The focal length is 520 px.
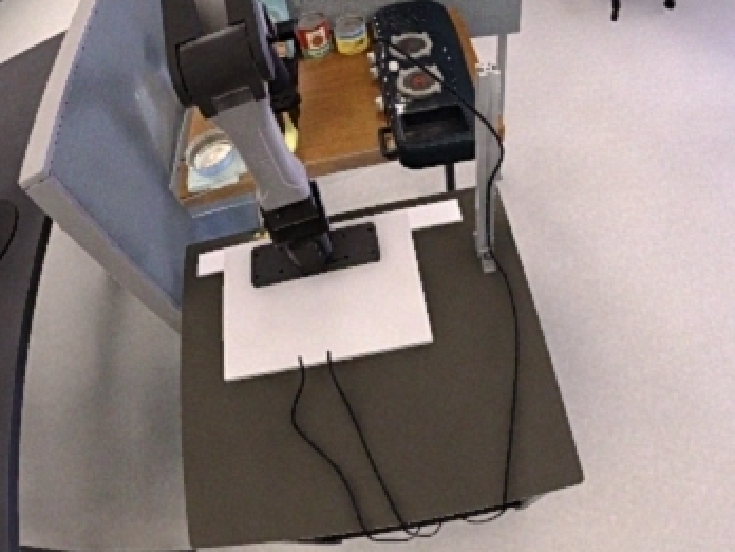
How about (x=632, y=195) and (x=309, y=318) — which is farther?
(x=632, y=195)

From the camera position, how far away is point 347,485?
2.033ft

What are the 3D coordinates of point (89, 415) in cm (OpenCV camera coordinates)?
(-91.7, 43.3, 150.7)

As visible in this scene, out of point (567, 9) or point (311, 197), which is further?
point (567, 9)

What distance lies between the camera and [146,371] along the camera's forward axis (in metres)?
1.543

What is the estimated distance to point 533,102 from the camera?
70.76 inches

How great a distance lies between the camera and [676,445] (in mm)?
1137

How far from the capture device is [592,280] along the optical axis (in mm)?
1413

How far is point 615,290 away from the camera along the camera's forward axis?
1.383 meters

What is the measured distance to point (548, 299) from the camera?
1.412 metres

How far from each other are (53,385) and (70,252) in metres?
0.543

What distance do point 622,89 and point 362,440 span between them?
5.778 ft

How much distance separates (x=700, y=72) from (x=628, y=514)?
5.862 feet

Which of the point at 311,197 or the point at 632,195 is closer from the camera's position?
the point at 311,197

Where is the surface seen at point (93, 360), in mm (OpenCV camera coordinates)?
(-936, 271, 1602)

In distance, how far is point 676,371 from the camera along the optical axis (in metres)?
1.231

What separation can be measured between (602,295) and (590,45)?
47.29 inches
